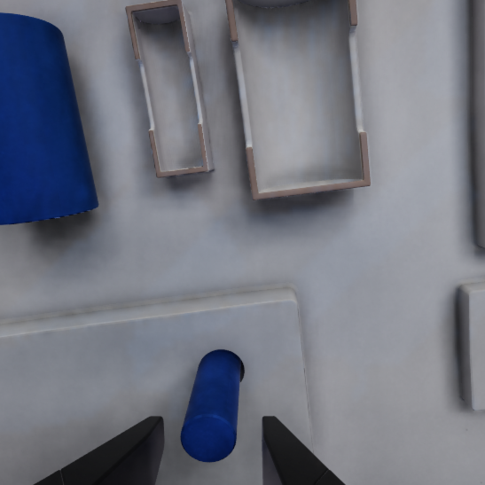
Operator: Horizontal and vertical move so the jaws point at the large blue cylinder at (x=29, y=124) (cm)?
Robot: left by 5.3 / up by 8.8
Operator: How much should the hand move in the plane at right angles to the fingers to point right at the spot at (x=243, y=105) (cm)?
Robot: right by 0.9 / up by 9.6
Operator: Measure the sideways offset of the spot at (x=320, y=410) from the jaws. Measure in cm.
Robot: right by 4.0
Operator: How much space is there between your fingertips and the blue peg at (x=215, y=381) (cm)? Just the number.
Robot: 1.3
Operator: In this camera frame, is the spot at (x=395, y=290) above or below where the gripper is pointing, i.e. should it move up or down?
Robot: up
Operator: If we only count the gripper's forward direction, how far is the spot at (x=395, y=290) from the fingertips (cm)? Just the number.
Robot: 4.2
Operator: What's the horizontal offset of the spot at (x=395, y=290) from the tool tip in this view (cm)?
Robot: right by 6.8
